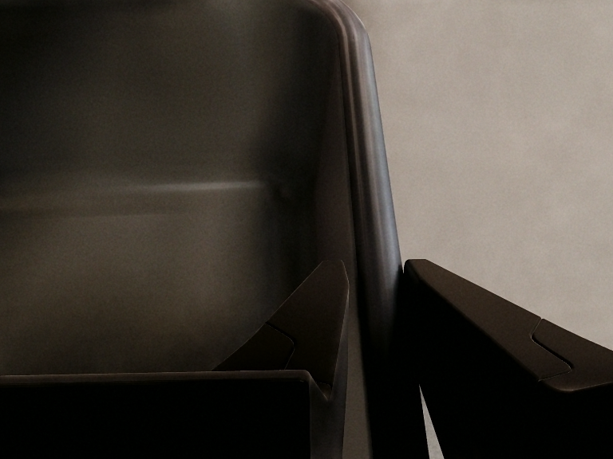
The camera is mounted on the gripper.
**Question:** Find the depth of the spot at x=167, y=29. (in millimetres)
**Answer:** 181 millimetres.

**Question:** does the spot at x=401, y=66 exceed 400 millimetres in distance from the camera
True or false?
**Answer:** False.

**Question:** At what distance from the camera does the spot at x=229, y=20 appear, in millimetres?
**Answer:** 179 millimetres.

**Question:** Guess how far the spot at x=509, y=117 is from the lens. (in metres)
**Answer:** 0.209 metres.

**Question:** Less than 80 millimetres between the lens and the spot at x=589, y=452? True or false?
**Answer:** True.

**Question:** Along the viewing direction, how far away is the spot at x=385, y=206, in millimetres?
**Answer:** 117 millimetres.

